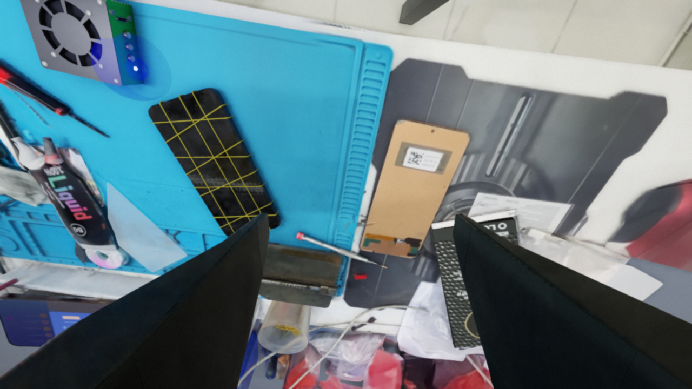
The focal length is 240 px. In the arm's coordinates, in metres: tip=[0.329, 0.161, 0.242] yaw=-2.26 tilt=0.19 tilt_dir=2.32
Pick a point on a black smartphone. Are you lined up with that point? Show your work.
Black smartphone: pixel (223, 178)
Where the gripper would land: (356, 145)
Error right in the image ≈ -0.146 m
Error up in the image ≈ -0.035 m
Image right, in the arm's axes = (cos(yaw), sin(yaw)) = (cos(-2.26), sin(-2.26)) = (-0.636, -0.772)
Image up, in the arm's axes = (-sin(yaw), cos(yaw)) = (0.772, -0.636)
Move = error right × image right + error up × image up = -0.146 × (-0.636, -0.772) + (-0.035) × (0.772, -0.636) = (0.066, 0.135) m
Target = tip + move = (0.329, 0.161) + (0.066, 0.135) = (0.395, 0.296) m
Distance to move = √(0.066² + 0.135²) = 0.150 m
Lined up (within 0.02 m)? 0.150 ≥ 0.02, so no
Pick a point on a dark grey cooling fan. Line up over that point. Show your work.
Dark grey cooling fan: pixel (99, 52)
Where the gripper would land: (356, 145)
Error right in the image ≈ -0.202 m
Error up in the image ≈ 0.083 m
Image right, in the arm's axes = (cos(yaw), sin(yaw)) = (cos(-2.26), sin(-2.26)) = (-0.636, -0.772)
Image up, in the arm's axes = (-sin(yaw), cos(yaw)) = (0.772, -0.636)
Move = error right × image right + error up × image up = -0.202 × (-0.636, -0.772) + 0.083 × (0.772, -0.636) = (0.193, 0.103) m
Target = tip + move = (0.329, 0.161) + (0.193, 0.103) = (0.522, 0.264) m
Distance to move = √(0.193² + 0.103²) = 0.219 m
Lined up already (within 0.02 m)? 0.219 ≥ 0.02, so no
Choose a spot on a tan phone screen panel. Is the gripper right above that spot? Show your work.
Tan phone screen panel: pixel (411, 152)
Where the gripper would land: (356, 145)
Error right in the image ≈ 0.057 m
Error up in the image ≈ -0.006 m
Image right, in the arm's axes = (cos(yaw), sin(yaw)) = (cos(-2.26), sin(-2.26)) = (-0.636, -0.772)
Image up, in the arm's axes = (-sin(yaw), cos(yaw)) = (0.772, -0.636)
Move = error right × image right + error up × image up = 0.057 × (-0.636, -0.772) + (-0.006) × (0.772, -0.636) = (-0.041, -0.040) m
Target = tip + move = (0.329, 0.161) + (-0.041, -0.040) = (0.288, 0.121) m
Distance to move = √((-0.041)² + (-0.040)²) = 0.057 m
Lined up (within 0.02 m)? 0.057 ≥ 0.02, so no
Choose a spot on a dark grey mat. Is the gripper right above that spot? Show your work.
Dark grey mat: pixel (545, 138)
Where the gripper would land: (356, 145)
Error right in the image ≈ 0.188 m
Error up in the image ≈ 0.009 m
Image right, in the arm's axes = (cos(yaw), sin(yaw)) = (cos(-2.26), sin(-2.26)) = (-0.636, -0.772)
Image up, in the arm's axes = (-sin(yaw), cos(yaw)) = (0.772, -0.636)
Move = error right × image right + error up × image up = 0.188 × (-0.636, -0.772) + 0.009 × (0.772, -0.636) = (-0.113, -0.151) m
Target = tip + move = (0.329, 0.161) + (-0.113, -0.151) = (0.216, 0.010) m
Distance to move = √((-0.113)² + (-0.151)²) = 0.189 m
Lined up (within 0.02 m)? 0.189 ≥ 0.02, so no
